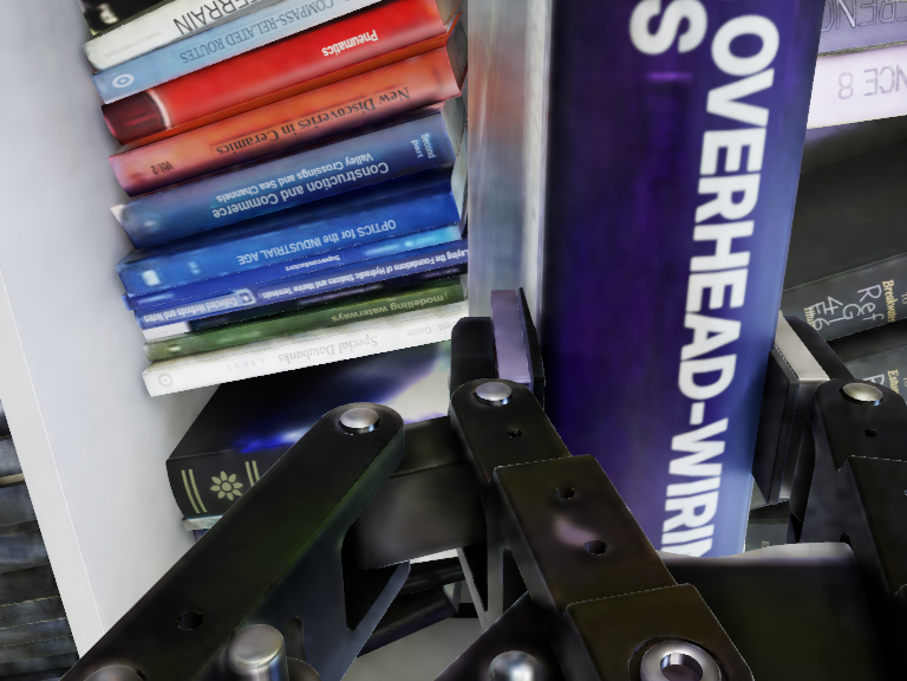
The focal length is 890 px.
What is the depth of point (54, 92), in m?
0.520
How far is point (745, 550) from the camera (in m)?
0.570
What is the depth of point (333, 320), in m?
0.605
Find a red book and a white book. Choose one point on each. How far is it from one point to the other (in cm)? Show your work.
Red book: pixel (289, 63), depth ≈ 54.6 cm
White book: pixel (344, 338), depth ≈ 59.5 cm
Offset in the image plane ≈ 17.1 cm
Depth offset = 59.5 - 54.6 = 4.9 cm
Straight-line distance = √(offset in the image plane² + depth offset²) = √(17.1² + 4.9²) = 17.8 cm
